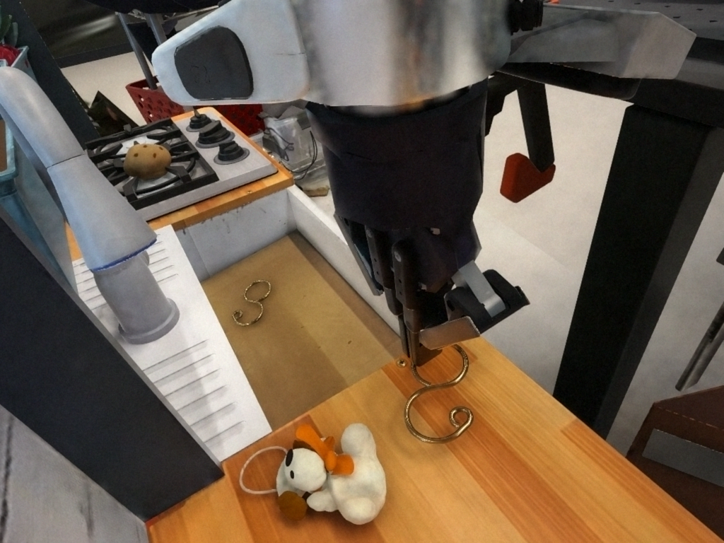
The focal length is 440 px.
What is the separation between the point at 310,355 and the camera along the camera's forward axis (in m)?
0.459

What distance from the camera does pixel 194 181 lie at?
540 millimetres

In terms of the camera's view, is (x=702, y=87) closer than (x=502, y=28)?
No

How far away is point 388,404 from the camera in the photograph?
0.294 metres

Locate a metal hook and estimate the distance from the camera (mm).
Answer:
[428, 384], 270 mm

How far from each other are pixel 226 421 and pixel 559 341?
2.991 ft

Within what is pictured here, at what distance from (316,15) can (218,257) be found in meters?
0.482

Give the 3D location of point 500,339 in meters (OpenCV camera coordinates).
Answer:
(0.334, 0.162, 1.050)

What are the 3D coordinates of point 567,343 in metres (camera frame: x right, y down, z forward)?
(0.274, 0.096, 0.582)

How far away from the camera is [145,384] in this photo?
205mm

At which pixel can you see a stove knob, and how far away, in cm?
(205,135), 64.3 cm

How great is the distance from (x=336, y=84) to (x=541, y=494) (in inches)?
9.17

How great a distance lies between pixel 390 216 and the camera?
0.587 ft

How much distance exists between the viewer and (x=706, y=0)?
343 millimetres

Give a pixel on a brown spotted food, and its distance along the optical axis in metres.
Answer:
[144, 154], 0.543 metres

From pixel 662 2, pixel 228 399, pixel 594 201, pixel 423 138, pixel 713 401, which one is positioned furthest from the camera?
pixel 594 201

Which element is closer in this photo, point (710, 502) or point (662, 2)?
point (662, 2)

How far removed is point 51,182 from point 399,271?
0.785 feet

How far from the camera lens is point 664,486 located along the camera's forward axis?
678 millimetres

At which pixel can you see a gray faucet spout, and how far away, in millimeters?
(79, 189), 221 millimeters

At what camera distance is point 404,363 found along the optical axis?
1.040 ft

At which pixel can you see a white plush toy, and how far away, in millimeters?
[362,498], 221 millimeters
